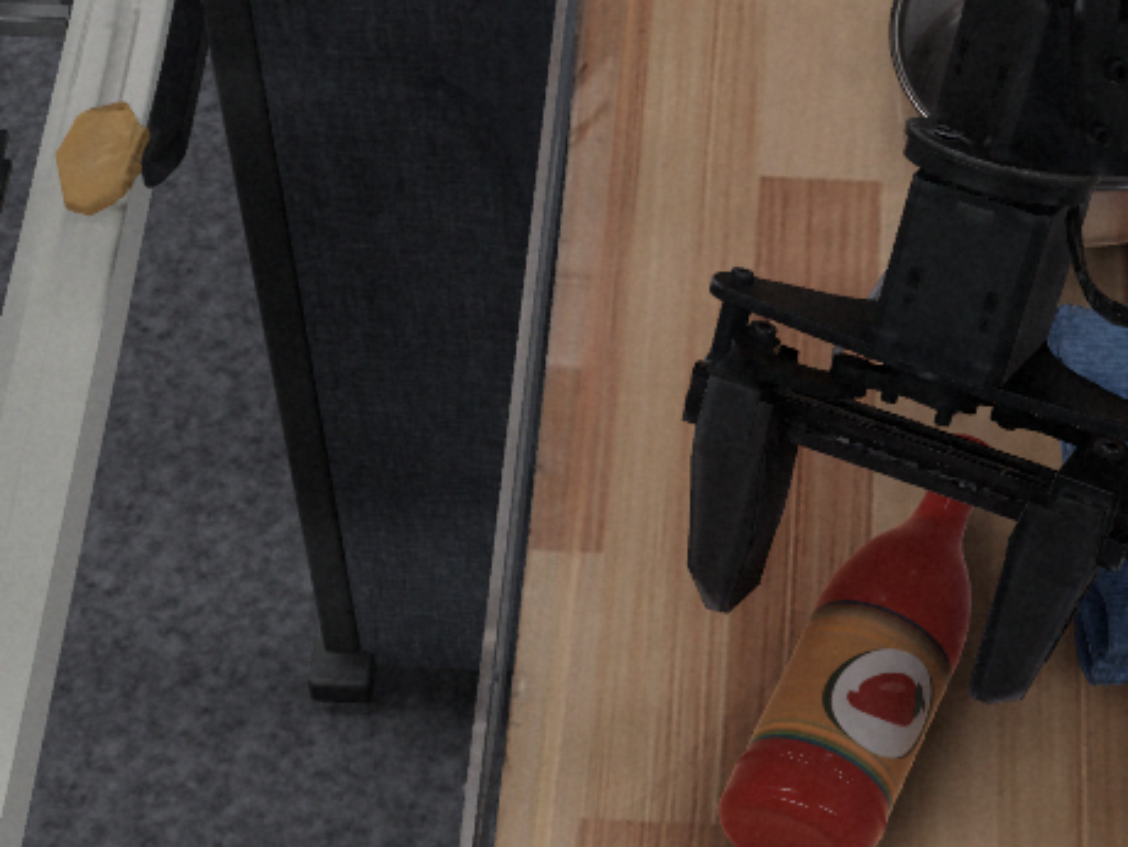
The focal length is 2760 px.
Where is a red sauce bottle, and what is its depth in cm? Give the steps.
Position in the image: (879, 671)
Endpoints: (793, 654), (934, 716)
Apparent size = √((934 − 793)² + (716 − 654)²) = 154 px
Real size ≈ 3.3 cm
Depth = focal length × real size ÷ apparent size = 2760 × 3.3 ÷ 154 = 59.1 cm
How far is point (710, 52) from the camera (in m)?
0.721
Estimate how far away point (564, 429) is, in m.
0.656
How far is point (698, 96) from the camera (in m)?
0.713
